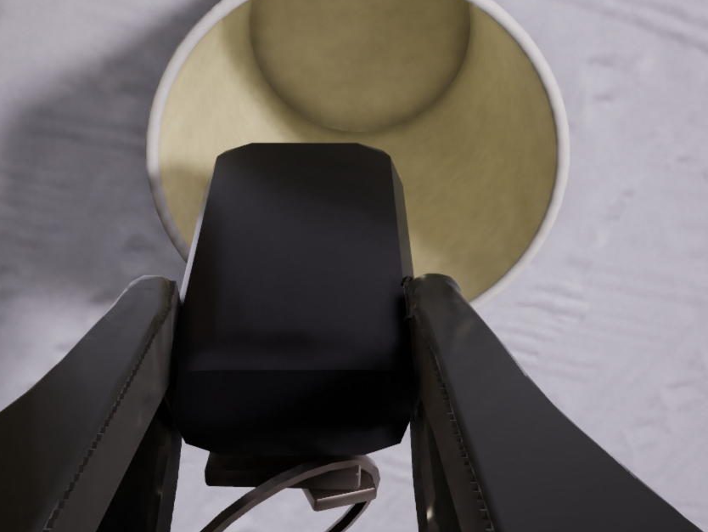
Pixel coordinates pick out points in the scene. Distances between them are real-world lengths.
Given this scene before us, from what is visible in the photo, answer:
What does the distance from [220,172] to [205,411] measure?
48 mm

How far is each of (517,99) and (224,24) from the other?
0.195 feet

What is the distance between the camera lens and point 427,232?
0.212 m

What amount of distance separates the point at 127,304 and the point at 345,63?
0.142 metres

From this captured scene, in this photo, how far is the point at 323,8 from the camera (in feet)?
0.777

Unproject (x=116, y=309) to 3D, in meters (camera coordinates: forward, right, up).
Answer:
(0.112, -0.026, -0.005)

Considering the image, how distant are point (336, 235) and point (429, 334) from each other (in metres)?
0.028

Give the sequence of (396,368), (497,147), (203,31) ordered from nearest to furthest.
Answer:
(396,368), (203,31), (497,147)

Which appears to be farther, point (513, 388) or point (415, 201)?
point (415, 201)

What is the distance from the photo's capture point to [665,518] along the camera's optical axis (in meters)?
0.074

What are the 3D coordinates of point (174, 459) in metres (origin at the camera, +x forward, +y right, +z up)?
(0.120, -0.021, -0.022)

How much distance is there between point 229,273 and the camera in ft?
0.403

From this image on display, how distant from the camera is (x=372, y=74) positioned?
245 millimetres

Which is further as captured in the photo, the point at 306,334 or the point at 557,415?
the point at 306,334

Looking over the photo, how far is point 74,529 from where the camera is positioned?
0.260ft

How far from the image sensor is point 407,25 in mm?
239

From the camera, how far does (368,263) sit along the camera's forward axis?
0.125 meters
